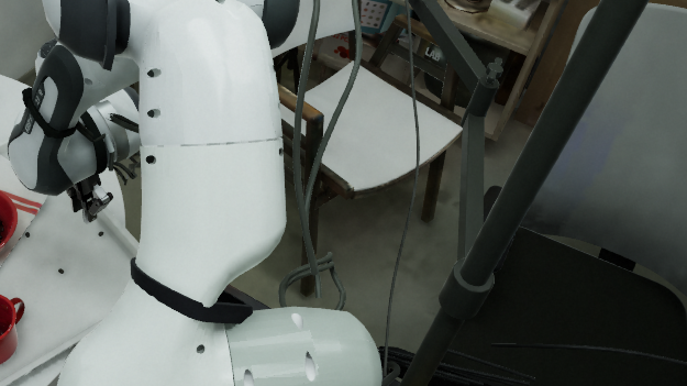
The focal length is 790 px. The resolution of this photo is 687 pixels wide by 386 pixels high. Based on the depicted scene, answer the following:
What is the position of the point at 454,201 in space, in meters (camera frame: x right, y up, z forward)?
(0.355, -0.027, 2.590)

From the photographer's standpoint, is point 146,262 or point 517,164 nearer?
point 146,262

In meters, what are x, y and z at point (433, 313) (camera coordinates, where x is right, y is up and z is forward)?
(0.253, -0.343, 2.281)

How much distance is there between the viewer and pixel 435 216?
2.53m

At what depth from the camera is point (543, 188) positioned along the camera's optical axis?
1850 mm

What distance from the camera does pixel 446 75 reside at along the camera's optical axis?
7.042ft

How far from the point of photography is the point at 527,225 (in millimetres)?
1979

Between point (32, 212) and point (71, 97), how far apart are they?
2.024 feet

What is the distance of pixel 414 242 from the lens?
2.44m

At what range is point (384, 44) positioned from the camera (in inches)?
89.75

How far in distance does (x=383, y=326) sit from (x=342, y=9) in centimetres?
90.1

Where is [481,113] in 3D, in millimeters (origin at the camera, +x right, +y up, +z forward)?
(162, 94, 943)

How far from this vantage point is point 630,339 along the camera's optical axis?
178.2cm

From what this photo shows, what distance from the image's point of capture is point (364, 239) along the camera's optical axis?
2.41 metres

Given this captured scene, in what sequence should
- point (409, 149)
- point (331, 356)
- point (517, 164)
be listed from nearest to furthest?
point (331, 356), point (517, 164), point (409, 149)

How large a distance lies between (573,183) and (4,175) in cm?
120.7

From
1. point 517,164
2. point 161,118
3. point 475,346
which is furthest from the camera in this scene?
point 475,346

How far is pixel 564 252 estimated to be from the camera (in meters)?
1.92

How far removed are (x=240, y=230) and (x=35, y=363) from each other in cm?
74.2

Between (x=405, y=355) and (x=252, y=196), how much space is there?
60.3 centimetres

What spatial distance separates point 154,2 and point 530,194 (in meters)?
0.34

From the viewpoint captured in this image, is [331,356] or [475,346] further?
[475,346]

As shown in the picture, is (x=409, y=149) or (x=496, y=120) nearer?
(x=409, y=149)
